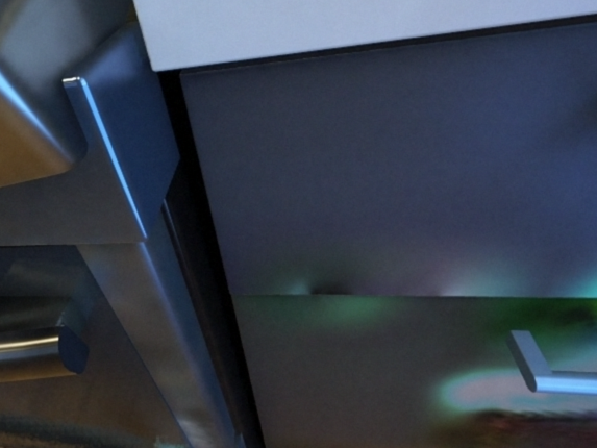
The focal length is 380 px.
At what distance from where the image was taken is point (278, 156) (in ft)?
0.641

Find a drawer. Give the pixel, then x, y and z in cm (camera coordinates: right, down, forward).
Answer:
(581, 396), at (20.8, 13.1, 35.7)

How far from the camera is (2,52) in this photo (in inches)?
2.97

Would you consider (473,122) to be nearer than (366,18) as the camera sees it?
No

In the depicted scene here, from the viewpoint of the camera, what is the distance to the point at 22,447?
0.340m

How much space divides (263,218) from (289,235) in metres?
0.021

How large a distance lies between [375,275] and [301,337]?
0.090 metres

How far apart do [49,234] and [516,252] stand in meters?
0.245

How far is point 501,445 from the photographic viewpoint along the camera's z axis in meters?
0.426

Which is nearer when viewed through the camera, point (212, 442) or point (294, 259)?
point (294, 259)

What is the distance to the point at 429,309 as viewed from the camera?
0.286 meters

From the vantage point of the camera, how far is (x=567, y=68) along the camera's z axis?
0.574ft

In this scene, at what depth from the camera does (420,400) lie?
373 millimetres

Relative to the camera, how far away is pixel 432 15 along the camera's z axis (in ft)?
0.456

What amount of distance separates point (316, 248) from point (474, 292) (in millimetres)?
103

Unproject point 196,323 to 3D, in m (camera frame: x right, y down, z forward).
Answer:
(-0.068, 0.064, 0.239)

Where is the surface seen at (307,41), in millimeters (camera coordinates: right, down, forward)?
(2, -68, 140)

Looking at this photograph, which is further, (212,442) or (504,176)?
(212,442)
